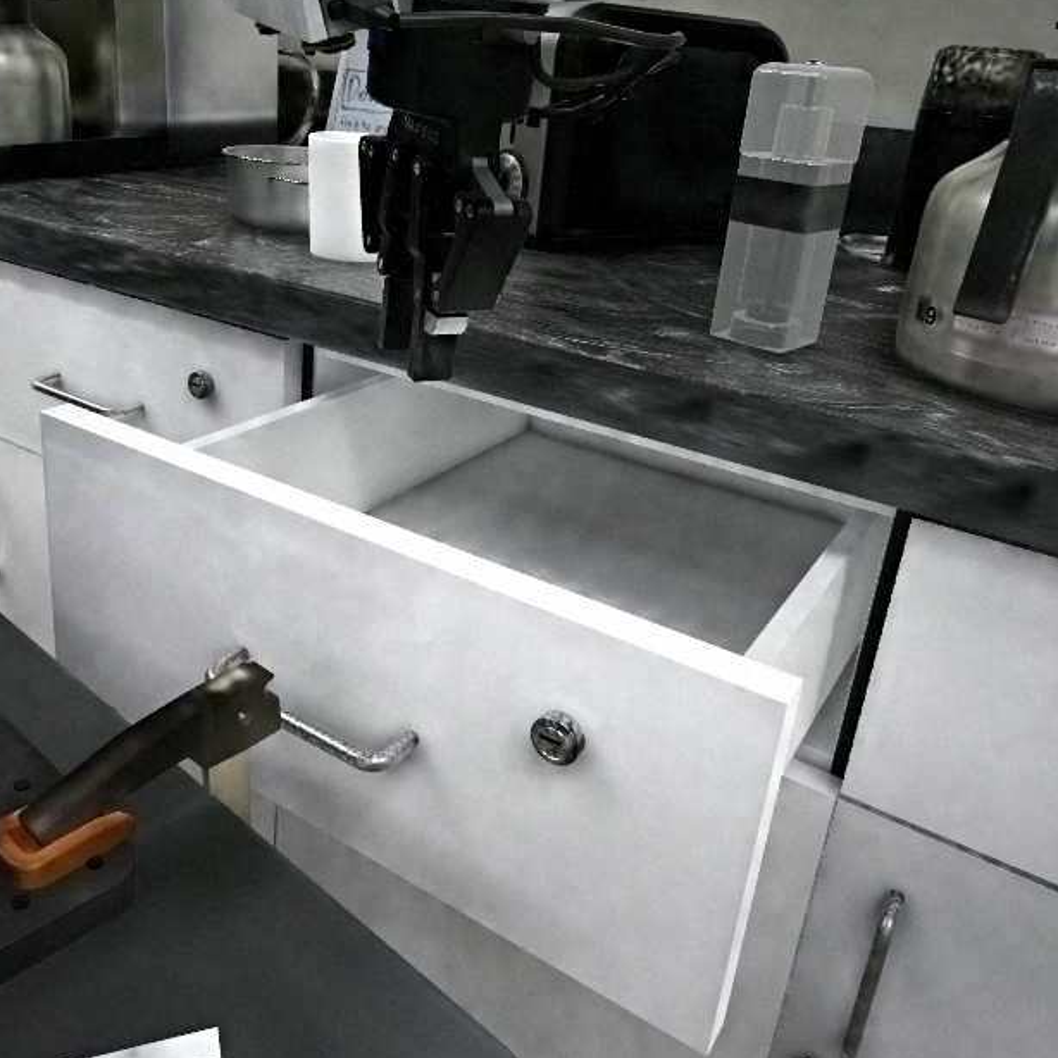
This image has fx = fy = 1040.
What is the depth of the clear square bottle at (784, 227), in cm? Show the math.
Real size ≈ 10.4 cm
Edges: (763, 349), (796, 162)
Size in the image = √((796 - 763)² + (349 - 162)²) = 190 px
Depth = focal length · real size / size in the image = 1040 · 10.4 / 190 = 56.9 cm
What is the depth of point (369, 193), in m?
0.527
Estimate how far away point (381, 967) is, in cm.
32.3
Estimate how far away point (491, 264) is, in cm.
45.0
